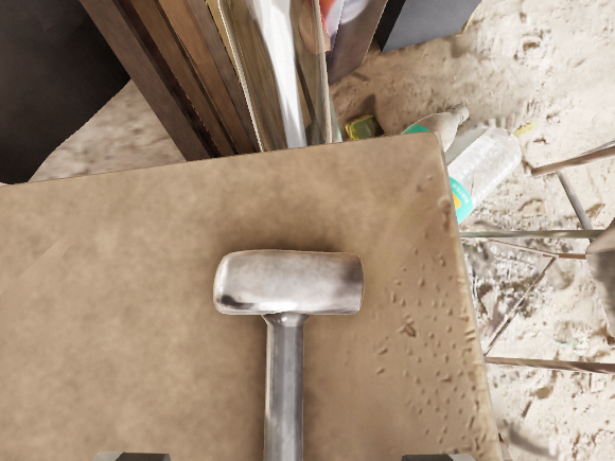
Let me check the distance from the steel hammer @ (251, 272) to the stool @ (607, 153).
20.4 inches
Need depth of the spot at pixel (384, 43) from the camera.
22.6 inches
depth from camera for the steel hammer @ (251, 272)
6.9 inches
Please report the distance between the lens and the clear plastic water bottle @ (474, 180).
19.9 inches
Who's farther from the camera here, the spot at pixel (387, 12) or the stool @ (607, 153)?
The spot at pixel (387, 12)
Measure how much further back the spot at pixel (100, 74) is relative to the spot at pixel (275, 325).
13.0 inches
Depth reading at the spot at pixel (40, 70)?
17.7 inches
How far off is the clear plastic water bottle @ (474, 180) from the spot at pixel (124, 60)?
18.7 inches
